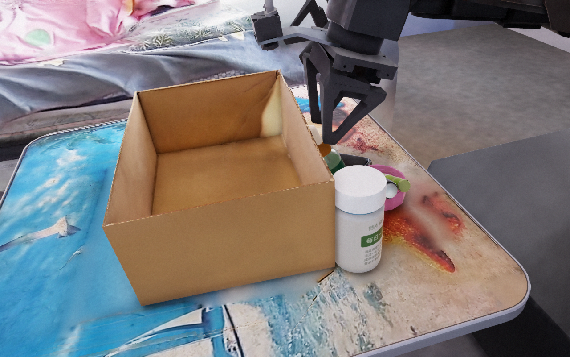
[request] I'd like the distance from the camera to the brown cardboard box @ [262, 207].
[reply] 387 mm
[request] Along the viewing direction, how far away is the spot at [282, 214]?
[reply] 396 mm
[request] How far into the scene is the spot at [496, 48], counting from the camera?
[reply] 2111 mm
